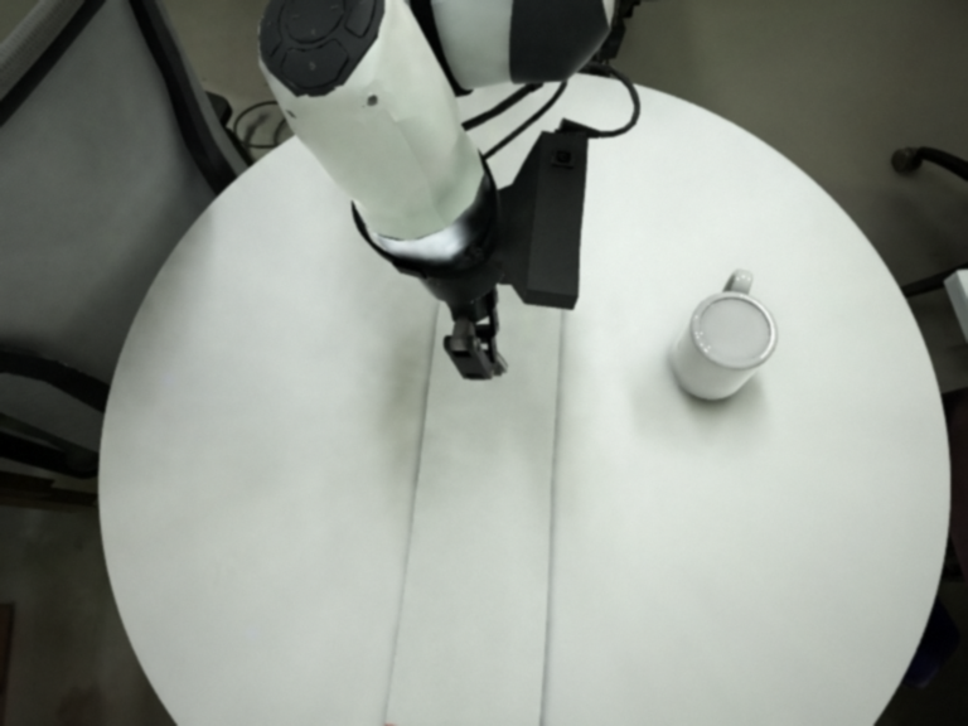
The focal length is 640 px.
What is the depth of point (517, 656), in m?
0.60
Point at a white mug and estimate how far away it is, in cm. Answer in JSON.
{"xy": [741, 340], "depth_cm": 60.5}
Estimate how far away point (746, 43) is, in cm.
180.0
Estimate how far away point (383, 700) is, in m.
0.60
